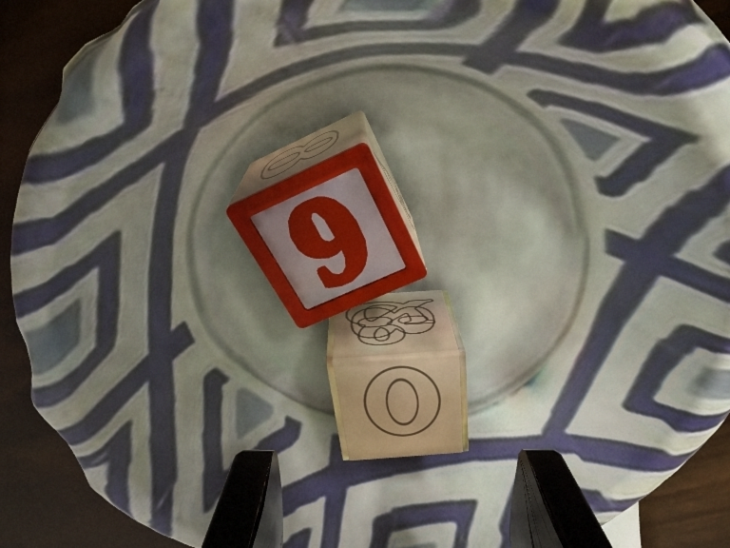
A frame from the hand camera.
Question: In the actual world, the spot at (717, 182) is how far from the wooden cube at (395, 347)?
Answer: roughly 2.6 in

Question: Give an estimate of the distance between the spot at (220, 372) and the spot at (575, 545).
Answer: roughly 4.0 in

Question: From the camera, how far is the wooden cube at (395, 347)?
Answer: roughly 4.7 in

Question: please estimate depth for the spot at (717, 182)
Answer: roughly 3.6 in

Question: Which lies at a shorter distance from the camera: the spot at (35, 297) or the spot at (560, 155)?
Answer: the spot at (35, 297)

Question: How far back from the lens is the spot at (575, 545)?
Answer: roughly 2.8 in

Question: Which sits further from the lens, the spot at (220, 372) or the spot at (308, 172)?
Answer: the spot at (220, 372)

